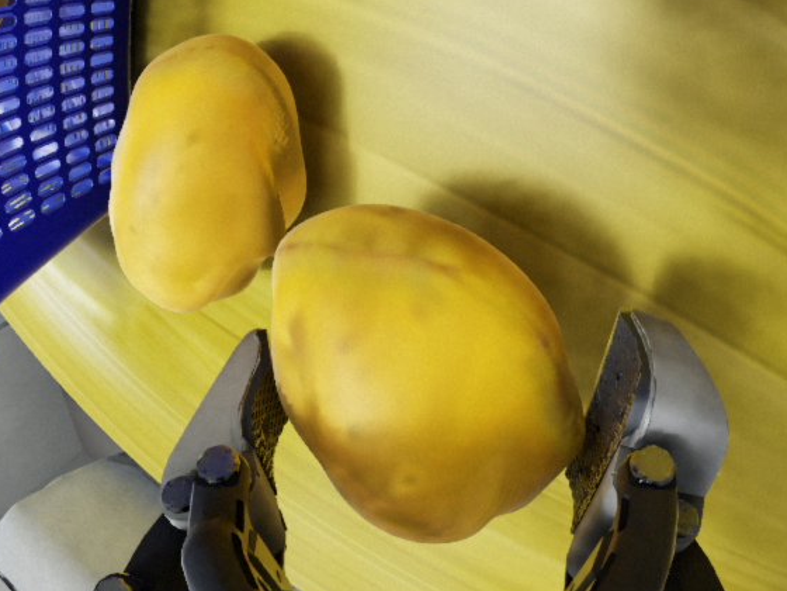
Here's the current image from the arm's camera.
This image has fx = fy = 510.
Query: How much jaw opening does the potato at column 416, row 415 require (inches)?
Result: 2.3 in
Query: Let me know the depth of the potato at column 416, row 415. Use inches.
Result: 3.5 in
